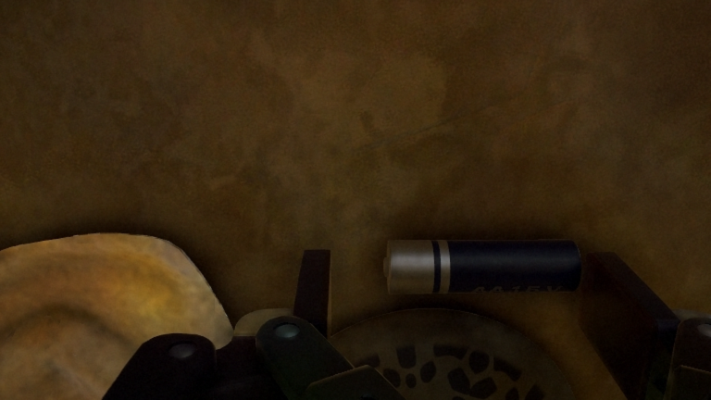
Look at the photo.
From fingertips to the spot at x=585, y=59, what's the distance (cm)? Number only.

6.5

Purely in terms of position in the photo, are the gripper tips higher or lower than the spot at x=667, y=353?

higher

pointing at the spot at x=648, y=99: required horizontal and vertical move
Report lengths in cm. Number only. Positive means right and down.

5.0, -4.6

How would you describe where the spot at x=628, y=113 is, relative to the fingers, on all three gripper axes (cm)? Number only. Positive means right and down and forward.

4.5, -4.2, 0.8

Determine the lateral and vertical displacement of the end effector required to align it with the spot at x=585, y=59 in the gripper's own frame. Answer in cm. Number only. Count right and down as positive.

3.2, -5.6

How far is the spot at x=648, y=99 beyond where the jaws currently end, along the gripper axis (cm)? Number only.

0.8

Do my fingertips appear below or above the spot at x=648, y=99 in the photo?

below

